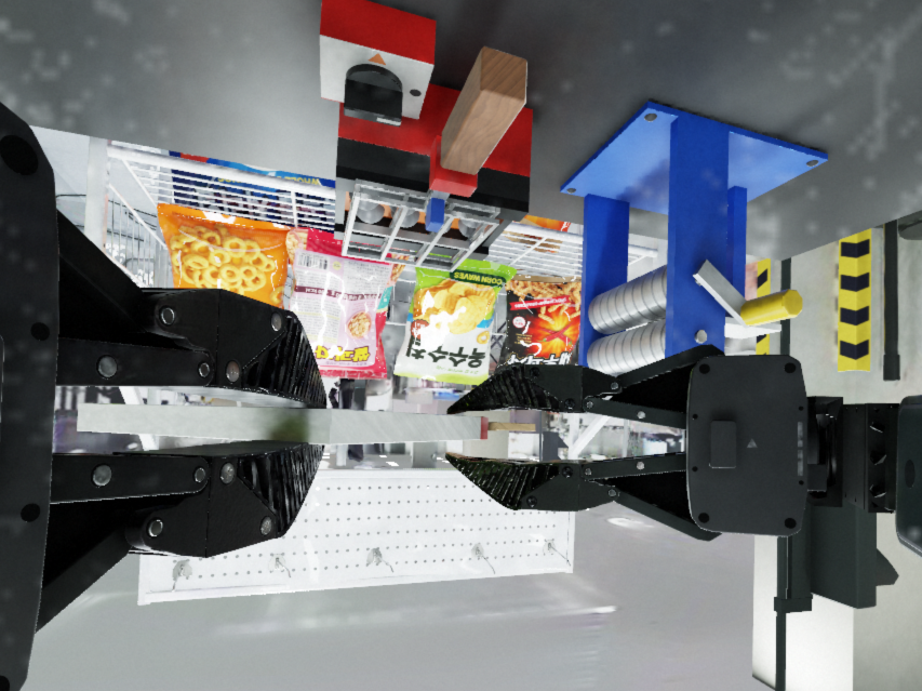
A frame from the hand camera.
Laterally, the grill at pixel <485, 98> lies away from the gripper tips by 2.3 inches to the right.
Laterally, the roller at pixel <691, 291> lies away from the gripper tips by 7.8 inches to the right.
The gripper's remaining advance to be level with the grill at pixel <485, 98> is 2.1 inches.
